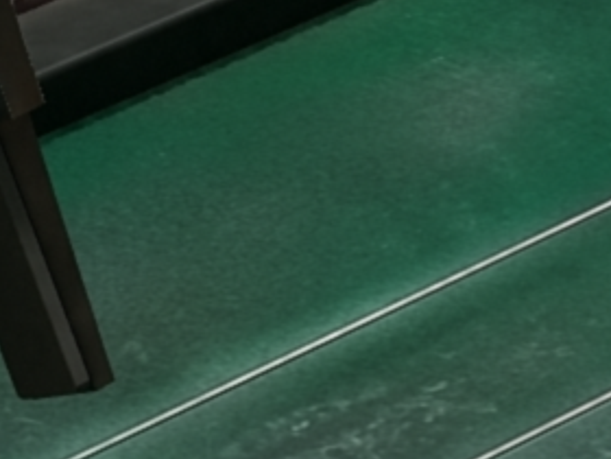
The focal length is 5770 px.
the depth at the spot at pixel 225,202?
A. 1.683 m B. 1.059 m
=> B. 1.059 m
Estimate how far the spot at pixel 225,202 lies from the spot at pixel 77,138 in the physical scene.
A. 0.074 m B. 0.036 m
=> B. 0.036 m
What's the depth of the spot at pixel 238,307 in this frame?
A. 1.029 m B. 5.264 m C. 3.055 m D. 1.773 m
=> A. 1.029 m
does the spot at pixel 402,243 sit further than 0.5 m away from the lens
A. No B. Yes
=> B. Yes
